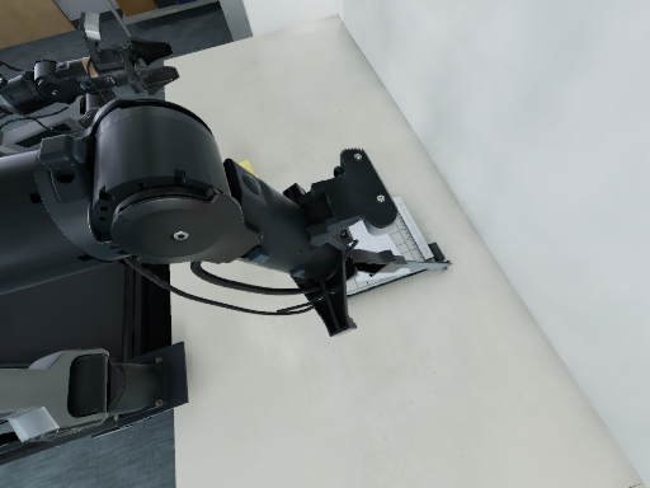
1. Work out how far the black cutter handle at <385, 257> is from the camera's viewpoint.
roughly 34.4 cm
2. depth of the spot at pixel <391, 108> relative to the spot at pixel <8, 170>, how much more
roughly 67.0 cm
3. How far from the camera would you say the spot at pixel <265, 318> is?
roughly 53.9 cm
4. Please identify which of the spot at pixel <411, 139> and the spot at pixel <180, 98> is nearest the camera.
the spot at pixel <411, 139>
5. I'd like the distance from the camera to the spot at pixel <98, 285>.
roughly 61.1 cm
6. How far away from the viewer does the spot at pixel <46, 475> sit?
roughly 108.8 cm
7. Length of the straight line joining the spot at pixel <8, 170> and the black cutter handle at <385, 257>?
roughly 32.1 cm
